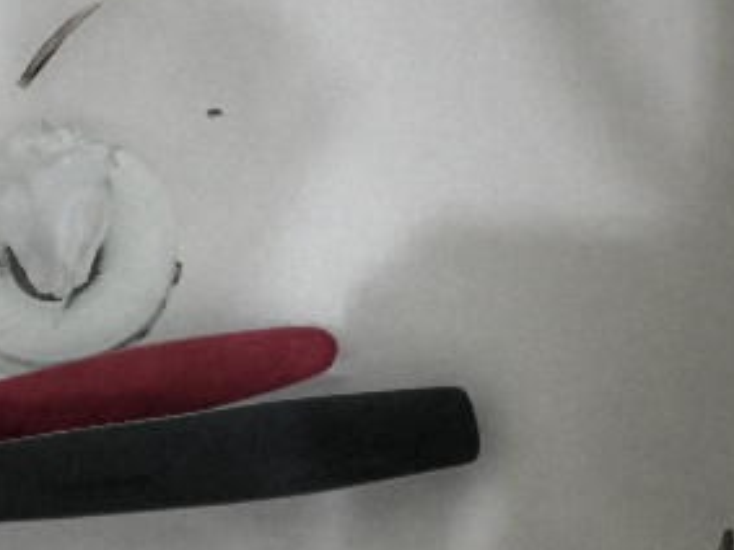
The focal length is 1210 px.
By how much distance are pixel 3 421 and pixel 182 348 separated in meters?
0.042

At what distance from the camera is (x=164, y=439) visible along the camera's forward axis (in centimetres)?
24.3

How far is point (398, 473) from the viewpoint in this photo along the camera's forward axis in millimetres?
254

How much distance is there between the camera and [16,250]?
0.284 m

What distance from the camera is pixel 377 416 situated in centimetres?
25.4

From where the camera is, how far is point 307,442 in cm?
24.9

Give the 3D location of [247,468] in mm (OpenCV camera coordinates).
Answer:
(-24, 39, 244)

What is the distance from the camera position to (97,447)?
0.788 ft

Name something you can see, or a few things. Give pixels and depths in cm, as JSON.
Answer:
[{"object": "crumpled white paper", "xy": [53, 182], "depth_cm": 28.6}, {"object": "black handled carving fork", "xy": [159, 470], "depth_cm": 24.1}]

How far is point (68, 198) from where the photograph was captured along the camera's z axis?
0.933ft

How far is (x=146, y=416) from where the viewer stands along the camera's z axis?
0.850 ft

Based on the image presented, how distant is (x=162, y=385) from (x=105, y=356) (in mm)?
16

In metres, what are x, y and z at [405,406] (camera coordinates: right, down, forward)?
(0.008, 0.027, 0.256)
